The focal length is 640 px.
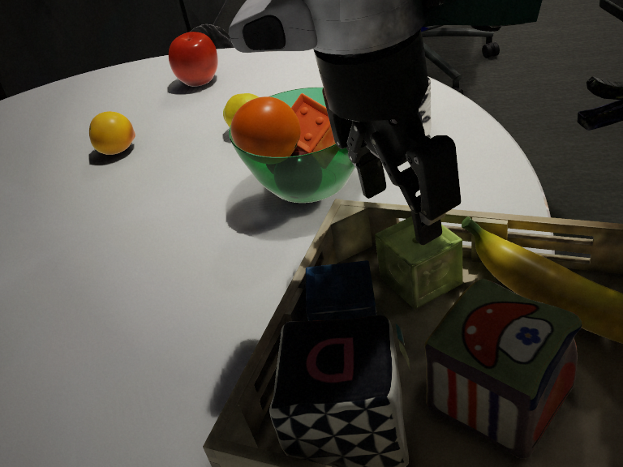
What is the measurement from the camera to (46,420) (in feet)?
1.75

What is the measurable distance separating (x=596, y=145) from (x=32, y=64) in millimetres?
1677

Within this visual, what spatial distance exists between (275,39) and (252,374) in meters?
0.24

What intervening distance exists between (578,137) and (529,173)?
5.024 ft

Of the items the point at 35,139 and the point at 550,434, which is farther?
the point at 35,139

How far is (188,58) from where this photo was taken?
0.96 metres

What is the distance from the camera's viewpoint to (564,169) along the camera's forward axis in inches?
76.44

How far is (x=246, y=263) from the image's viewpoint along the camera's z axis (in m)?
0.65

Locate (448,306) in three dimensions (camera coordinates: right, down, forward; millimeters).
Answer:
(119, 63, 554)

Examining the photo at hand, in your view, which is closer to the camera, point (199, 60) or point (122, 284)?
point (122, 284)

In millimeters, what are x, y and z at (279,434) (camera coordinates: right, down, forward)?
(-21, 130, 414)

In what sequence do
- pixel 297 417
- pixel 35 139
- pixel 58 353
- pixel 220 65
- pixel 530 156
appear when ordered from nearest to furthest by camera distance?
pixel 297 417 < pixel 58 353 < pixel 35 139 < pixel 220 65 < pixel 530 156

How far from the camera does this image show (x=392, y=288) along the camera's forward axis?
57.9cm

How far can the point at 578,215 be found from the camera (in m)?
1.77

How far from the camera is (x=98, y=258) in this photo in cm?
69.8

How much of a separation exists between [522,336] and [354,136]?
19.6 centimetres

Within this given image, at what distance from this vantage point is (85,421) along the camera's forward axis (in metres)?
0.53
